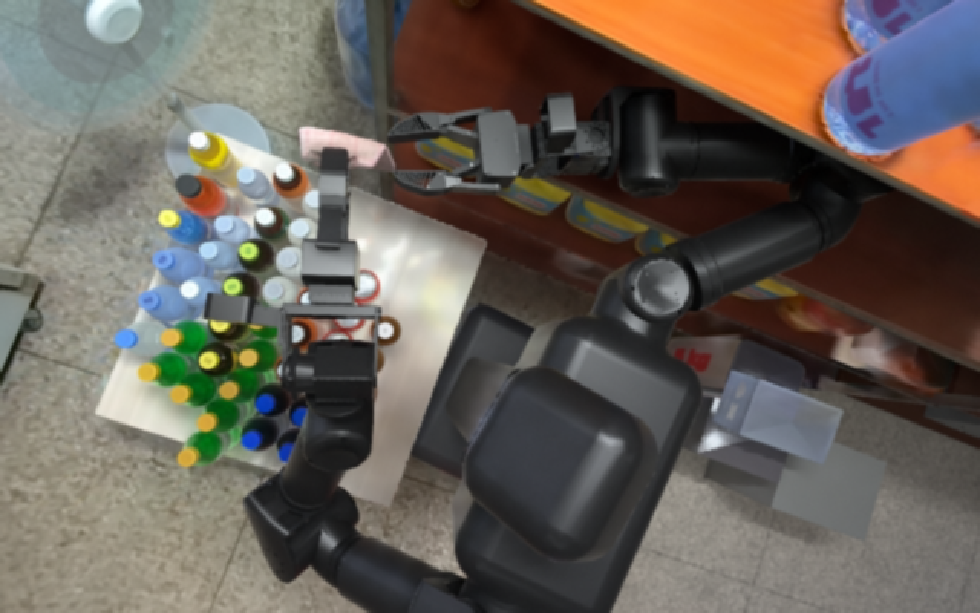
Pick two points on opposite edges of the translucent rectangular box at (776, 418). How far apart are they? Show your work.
Actual span: about 14.9 cm
Opposite edges: (767, 445), (788, 389)
Apparent span = sqrt((788 - 767)^2 + (445 - 389)^2) = 60 px
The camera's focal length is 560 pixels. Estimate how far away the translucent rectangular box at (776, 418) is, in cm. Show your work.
Distance from the camera = focal length * actual span / apparent span = 560 * 14.9 / 60 = 139.1 cm
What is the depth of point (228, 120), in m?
1.70
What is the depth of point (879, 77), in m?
0.49
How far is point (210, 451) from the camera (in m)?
1.00
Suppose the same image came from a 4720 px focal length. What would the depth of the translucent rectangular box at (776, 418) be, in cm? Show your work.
Distance from the camera = focal length * actual span / apparent span = 4720 * 14.9 / 60 = 1172.1 cm
